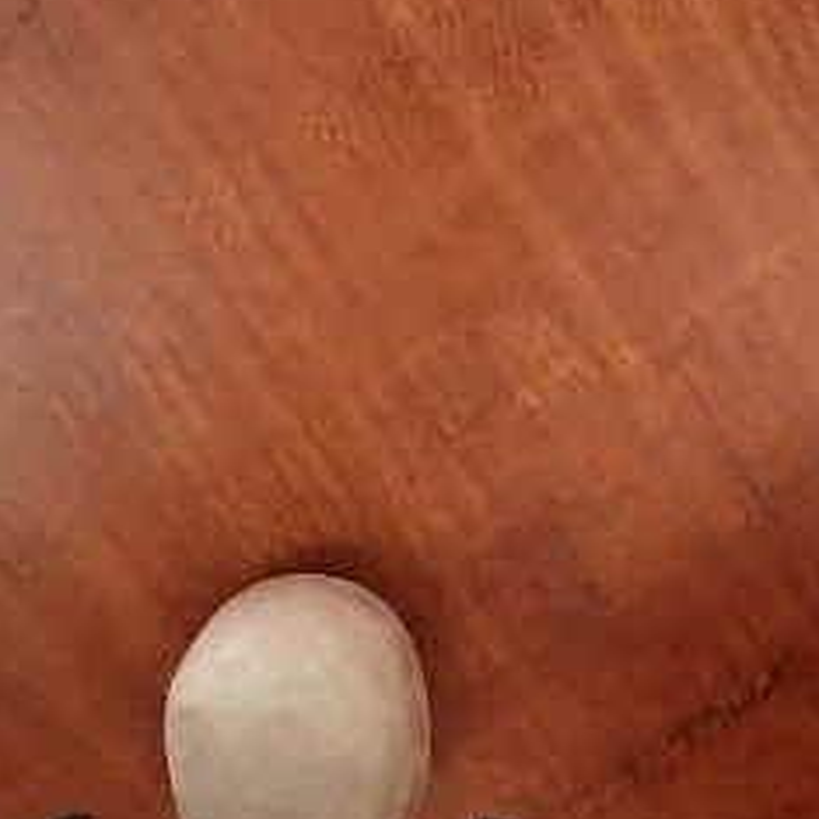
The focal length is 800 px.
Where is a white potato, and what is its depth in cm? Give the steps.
Pixel: (271, 810)
Opposite edges: (164, 740), (429, 740)
Size in pixels = 429 − 164 = 265 px
Real size ≈ 4.3 cm
Distance = focal length × real size ÷ size in pixels = 800 × 4.3 ÷ 265 = 13.0 cm
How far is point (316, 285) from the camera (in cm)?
14.3
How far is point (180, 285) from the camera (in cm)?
14.3
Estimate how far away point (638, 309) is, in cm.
14.3
